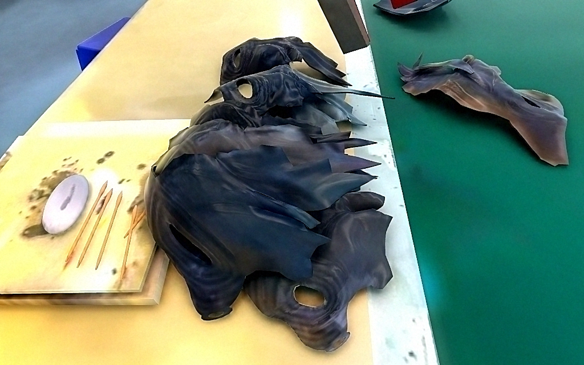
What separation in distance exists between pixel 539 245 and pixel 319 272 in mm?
158

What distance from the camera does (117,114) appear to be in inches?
14.11

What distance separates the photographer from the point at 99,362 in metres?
0.193

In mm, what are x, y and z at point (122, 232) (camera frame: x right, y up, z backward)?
(-117, -35, -233)

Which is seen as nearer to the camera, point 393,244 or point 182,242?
point 182,242

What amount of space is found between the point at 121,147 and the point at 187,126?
0.058m

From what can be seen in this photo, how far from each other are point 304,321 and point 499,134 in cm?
25.3

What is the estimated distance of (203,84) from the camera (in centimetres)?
39.0

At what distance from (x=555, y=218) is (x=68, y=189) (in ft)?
1.189

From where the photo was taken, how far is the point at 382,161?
0.292m

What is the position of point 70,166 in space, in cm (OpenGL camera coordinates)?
(-18.4, 1.3, -27.8)

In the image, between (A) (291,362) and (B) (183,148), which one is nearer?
(A) (291,362)

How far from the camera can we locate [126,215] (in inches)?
9.53

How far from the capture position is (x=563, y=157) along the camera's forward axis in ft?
0.924

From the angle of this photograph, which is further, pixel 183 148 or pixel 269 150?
pixel 183 148

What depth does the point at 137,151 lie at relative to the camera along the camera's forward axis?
286 millimetres

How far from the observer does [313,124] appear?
287 millimetres
